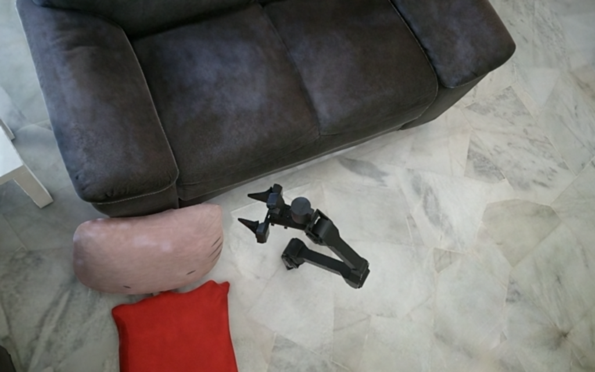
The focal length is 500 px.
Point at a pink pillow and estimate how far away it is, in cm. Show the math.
Pixel: (183, 246)
Edge pixels: (72, 263), (223, 241)
Size in pixels = sqrt((223 - 72)^2 + (263 - 241)^2) = 153 px
Actual size ≈ 47.2 cm
Depth = focal length * actual size / size in pixels = 500 * 47.2 / 153 = 154.2 cm
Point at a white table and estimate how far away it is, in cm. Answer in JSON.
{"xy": [8, 168], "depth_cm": 145.4}
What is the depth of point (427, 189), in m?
2.105
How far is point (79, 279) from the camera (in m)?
1.635
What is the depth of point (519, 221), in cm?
213.9
